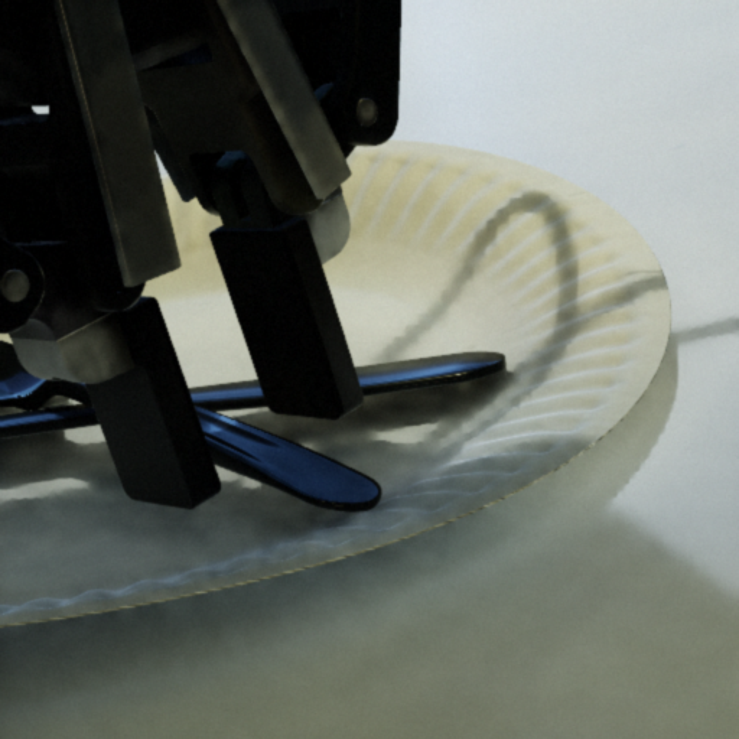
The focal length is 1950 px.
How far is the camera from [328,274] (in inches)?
18.13

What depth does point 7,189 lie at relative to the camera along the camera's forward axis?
0.33 metres

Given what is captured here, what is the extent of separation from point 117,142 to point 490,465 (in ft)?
0.28

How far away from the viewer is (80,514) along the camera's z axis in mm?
376

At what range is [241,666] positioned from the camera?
316 millimetres

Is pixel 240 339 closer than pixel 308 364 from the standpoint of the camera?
No

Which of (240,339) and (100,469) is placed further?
(240,339)

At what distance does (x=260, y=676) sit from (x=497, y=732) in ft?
0.15

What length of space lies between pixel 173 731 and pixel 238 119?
10.6 centimetres

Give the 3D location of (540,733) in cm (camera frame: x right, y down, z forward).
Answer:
(2.5, 5.2, 28.1)

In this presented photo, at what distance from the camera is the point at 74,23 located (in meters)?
0.30

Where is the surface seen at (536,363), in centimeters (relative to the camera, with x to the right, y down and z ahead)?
(3.3, -0.1, 38.4)

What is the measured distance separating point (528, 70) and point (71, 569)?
0.29 metres

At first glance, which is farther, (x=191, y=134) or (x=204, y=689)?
(x=191, y=134)

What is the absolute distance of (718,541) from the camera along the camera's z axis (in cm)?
31.9

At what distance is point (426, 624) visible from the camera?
315 millimetres

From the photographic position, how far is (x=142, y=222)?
0.32 m
